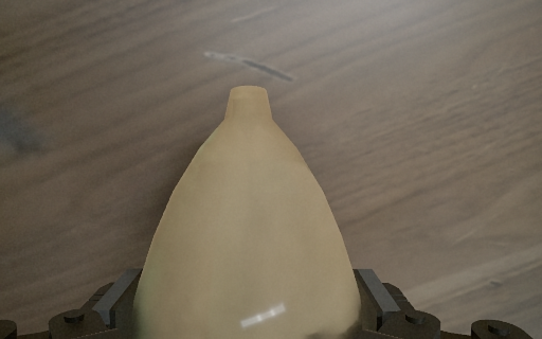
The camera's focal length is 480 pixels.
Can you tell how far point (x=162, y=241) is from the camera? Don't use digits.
thirteen centimetres
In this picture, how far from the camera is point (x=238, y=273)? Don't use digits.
twelve centimetres
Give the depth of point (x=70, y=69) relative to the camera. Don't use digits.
twenty centimetres
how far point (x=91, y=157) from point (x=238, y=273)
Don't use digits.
eleven centimetres
